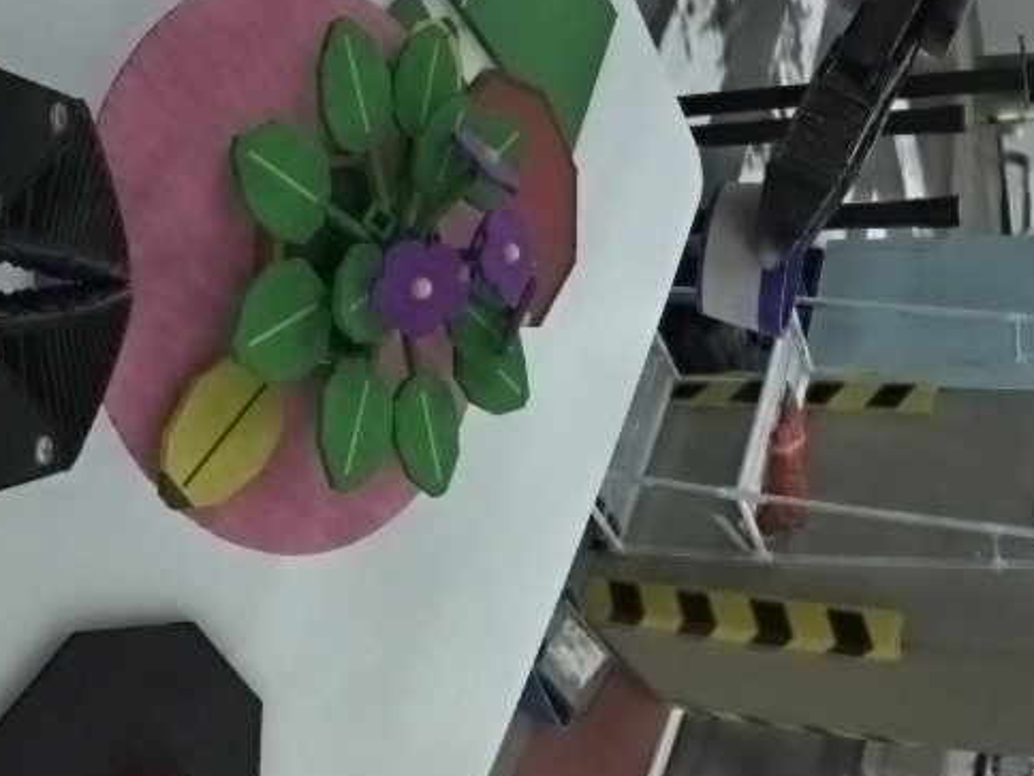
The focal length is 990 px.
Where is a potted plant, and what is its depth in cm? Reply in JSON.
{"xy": [319, 238], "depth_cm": 31.0}
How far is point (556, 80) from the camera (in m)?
0.678
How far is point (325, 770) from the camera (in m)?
0.481
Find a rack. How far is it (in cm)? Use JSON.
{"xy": [748, 484], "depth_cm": 203.5}
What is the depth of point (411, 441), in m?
0.306
